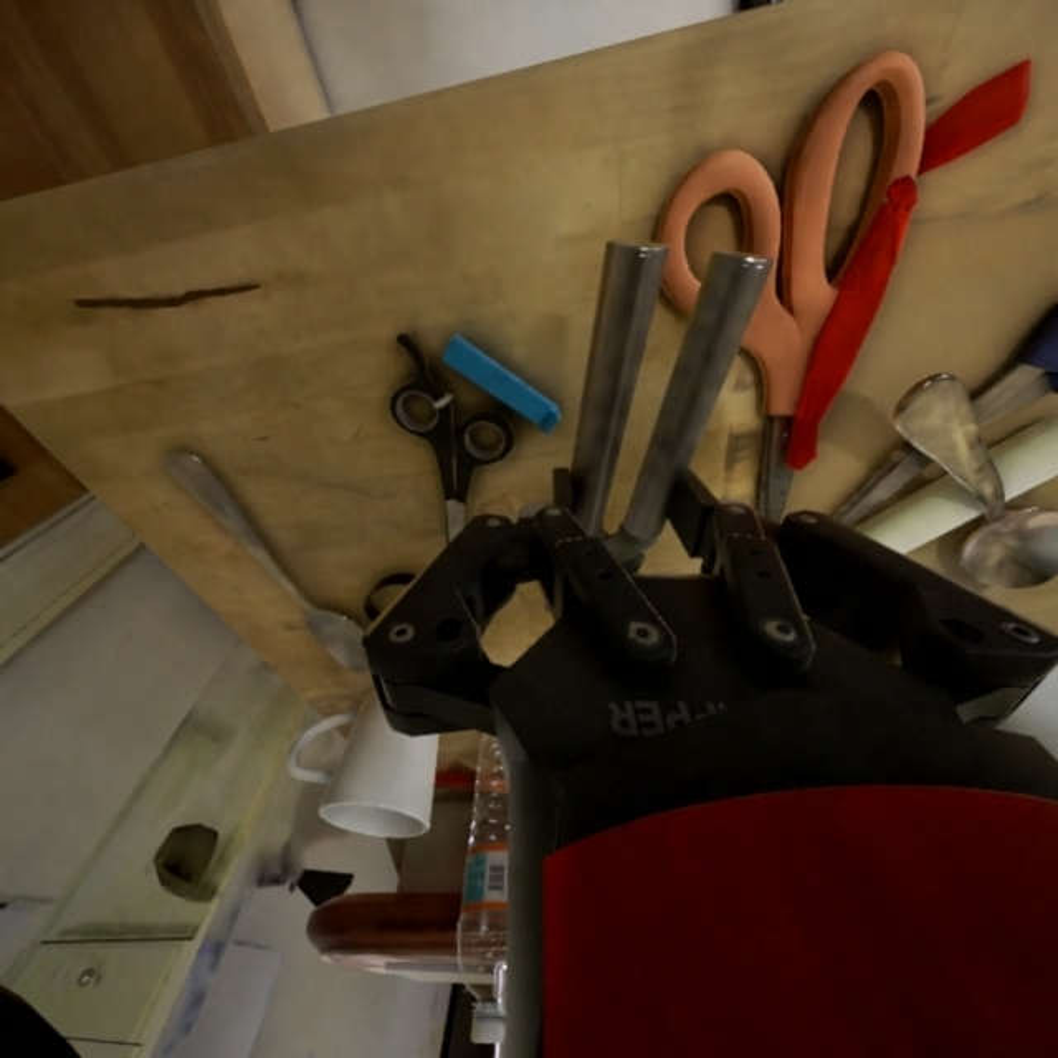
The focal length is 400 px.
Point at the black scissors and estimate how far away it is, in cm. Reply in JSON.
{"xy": [452, 480], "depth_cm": 21.8}
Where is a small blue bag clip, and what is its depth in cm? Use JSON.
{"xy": [513, 386], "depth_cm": 18.2}
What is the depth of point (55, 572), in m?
1.082
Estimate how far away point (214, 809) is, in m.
1.146
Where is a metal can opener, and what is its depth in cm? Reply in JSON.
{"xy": [660, 476], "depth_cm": 14.8}
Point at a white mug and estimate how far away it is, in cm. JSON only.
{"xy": [392, 784], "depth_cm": 28.9}
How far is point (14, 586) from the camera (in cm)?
100.0
